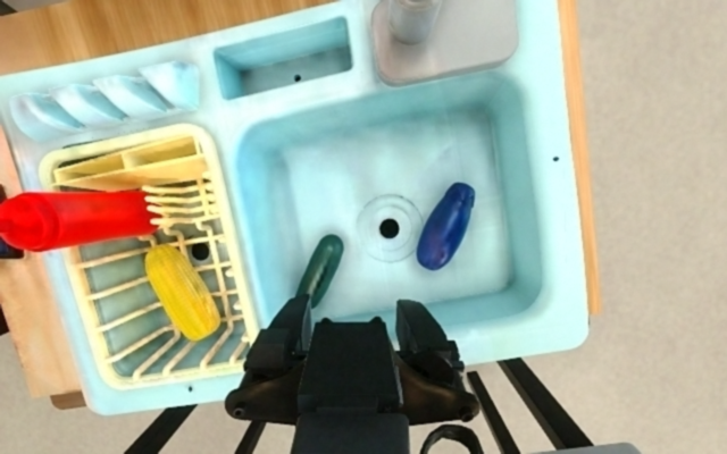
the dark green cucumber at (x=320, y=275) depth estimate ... 10 in.
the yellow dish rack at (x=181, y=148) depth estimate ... 9 in.
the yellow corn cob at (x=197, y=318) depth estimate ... 10 in.
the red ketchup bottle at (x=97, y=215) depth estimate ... 8 in.
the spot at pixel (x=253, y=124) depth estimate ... 9 in.
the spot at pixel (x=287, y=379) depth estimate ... 5 in.
